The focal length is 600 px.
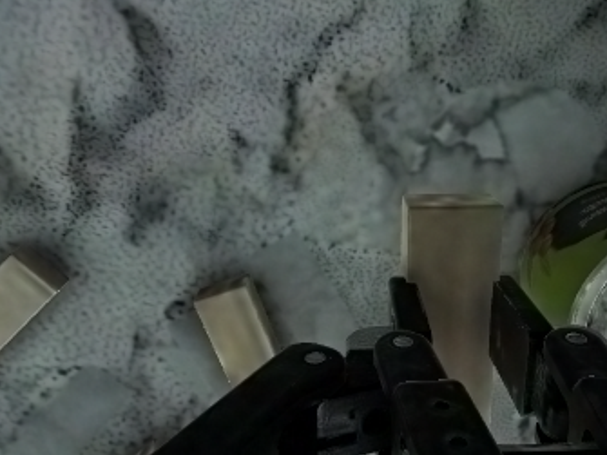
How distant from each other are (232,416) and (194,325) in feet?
0.636

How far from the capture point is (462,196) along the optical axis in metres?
0.162

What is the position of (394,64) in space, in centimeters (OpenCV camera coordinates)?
(3.9, -6.8, 24.9)

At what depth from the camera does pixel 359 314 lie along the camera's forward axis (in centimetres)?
28.6

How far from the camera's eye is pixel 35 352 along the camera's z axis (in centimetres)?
29.8

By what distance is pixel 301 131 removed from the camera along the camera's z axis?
0.259m

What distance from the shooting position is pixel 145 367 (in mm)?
299

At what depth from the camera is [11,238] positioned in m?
0.280

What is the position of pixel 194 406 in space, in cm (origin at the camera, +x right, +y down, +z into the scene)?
(-5.3, 8.9, 30.5)

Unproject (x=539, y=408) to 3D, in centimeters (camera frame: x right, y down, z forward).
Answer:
(5.2, 3.9, 12.9)

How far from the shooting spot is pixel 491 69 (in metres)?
0.248

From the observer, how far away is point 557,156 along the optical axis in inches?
10.17

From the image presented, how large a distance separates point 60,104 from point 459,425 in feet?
0.743

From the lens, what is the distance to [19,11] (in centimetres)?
24.9

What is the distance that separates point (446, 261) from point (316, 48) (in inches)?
5.01

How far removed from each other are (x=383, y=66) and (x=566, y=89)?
79mm
